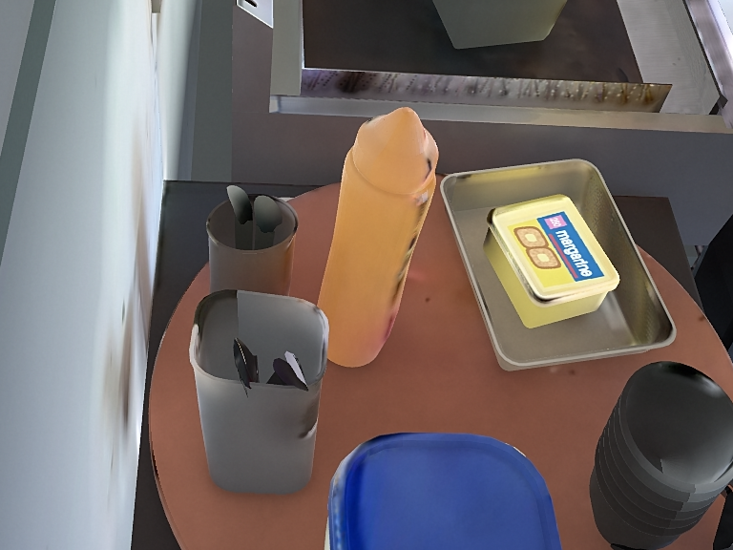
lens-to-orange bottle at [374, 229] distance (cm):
80.9
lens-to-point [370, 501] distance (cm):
69.4
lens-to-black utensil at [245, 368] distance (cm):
73.1
